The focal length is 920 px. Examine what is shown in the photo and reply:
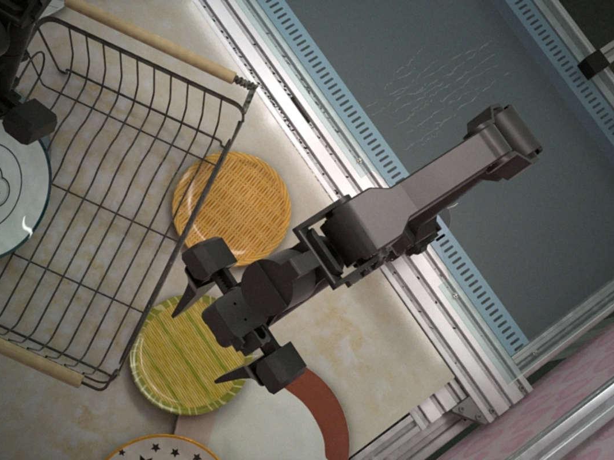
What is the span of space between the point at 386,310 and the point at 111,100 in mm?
532

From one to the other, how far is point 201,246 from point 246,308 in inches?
3.73

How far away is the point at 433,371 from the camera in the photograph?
4.600 ft

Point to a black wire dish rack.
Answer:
[21, 355]

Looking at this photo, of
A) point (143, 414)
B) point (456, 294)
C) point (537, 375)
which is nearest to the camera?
point (143, 414)

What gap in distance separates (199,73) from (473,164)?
23.90 inches

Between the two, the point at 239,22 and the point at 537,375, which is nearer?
the point at 239,22

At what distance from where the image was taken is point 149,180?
4.622ft

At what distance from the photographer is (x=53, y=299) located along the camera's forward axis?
1.351 metres

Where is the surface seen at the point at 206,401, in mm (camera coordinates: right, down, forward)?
(-143, 244, 1320)

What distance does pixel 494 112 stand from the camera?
1082 millimetres

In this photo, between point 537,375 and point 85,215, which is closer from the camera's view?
point 85,215

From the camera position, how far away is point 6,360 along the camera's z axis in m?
1.323

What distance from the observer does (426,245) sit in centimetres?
133.0

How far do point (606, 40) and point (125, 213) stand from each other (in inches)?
61.76

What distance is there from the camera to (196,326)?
1.358 metres

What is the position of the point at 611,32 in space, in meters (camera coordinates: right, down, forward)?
(0.814, -0.527, 2.445)

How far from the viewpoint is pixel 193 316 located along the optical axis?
1.363 m
